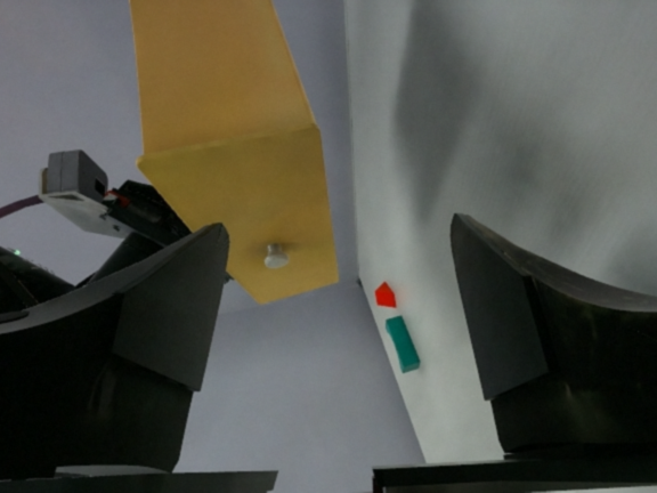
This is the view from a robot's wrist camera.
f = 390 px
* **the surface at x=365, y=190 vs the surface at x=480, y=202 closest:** surface at x=480, y=202
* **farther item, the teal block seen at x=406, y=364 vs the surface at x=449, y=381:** teal block seen at x=406, y=364
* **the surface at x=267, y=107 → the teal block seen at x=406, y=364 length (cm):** 44
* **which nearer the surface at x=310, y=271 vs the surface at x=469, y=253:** surface at x=469, y=253
